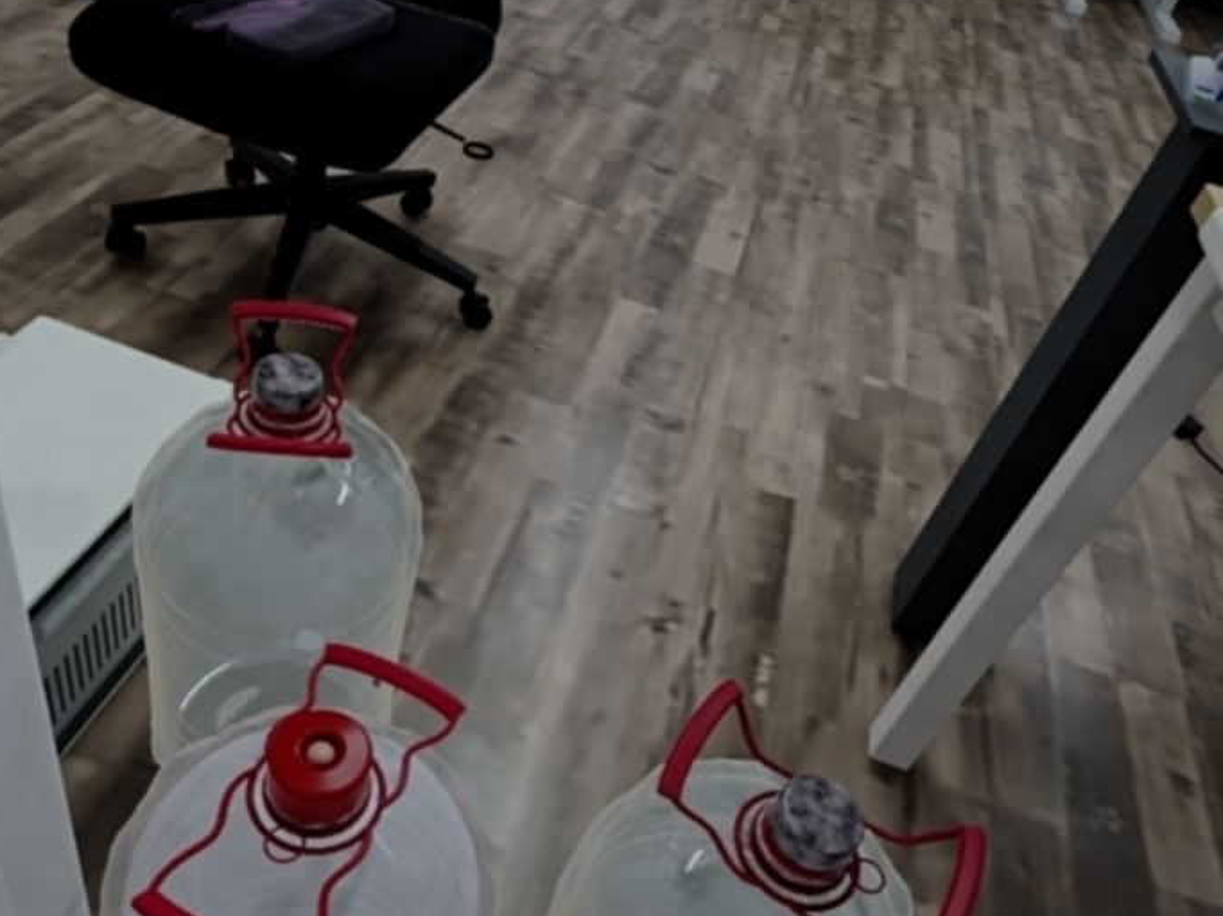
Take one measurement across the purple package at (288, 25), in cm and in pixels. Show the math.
True size ≈ 31.2 cm
Edge pixels: (181, 28), (390, 24)
Size in pixels = √((390 − 181)² + (28 − 24)²) = 209 px
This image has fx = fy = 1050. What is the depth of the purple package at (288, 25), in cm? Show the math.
Depth = focal length × true size ÷ size in pixels = 1050 × 31.2 ÷ 209 = 156.7 cm
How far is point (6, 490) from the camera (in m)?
1.06
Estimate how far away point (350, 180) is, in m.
1.90
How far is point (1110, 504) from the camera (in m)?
1.03
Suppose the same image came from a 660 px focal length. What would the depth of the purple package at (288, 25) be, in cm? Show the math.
Depth = focal length × true size ÷ size in pixels = 660 × 31.2 ÷ 209 = 98.5 cm
